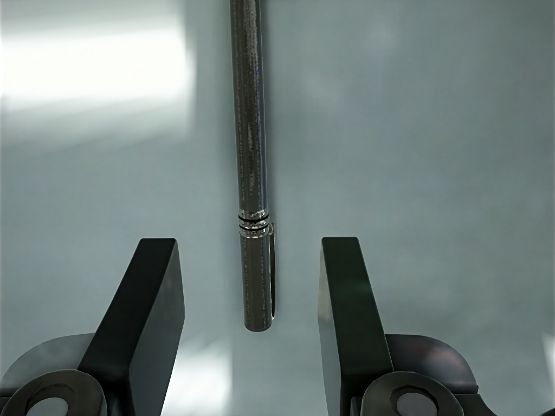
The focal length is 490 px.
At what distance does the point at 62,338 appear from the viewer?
0.076 m

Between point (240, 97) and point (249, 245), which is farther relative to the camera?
point (249, 245)

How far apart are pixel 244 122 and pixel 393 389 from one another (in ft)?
0.342

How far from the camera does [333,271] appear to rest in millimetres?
87

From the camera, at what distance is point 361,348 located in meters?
0.070

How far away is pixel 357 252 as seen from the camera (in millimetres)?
92

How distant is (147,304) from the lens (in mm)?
79

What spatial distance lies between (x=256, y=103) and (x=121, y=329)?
0.297 feet

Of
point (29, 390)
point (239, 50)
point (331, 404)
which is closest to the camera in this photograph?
point (29, 390)

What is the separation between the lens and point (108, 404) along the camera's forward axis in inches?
2.55

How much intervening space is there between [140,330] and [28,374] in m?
0.016

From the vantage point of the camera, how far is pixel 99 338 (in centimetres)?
7.2

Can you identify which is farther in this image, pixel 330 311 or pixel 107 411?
pixel 330 311

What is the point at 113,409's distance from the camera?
6.5 cm

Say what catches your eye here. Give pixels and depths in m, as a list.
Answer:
- dark pen (253, 192): 0.160 m

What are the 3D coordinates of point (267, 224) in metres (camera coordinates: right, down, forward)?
(-0.003, 0.006, 0.168)

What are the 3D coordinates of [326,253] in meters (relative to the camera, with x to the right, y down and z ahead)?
(0.009, 0.009, 0.092)

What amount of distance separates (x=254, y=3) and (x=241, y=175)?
2.03 inches
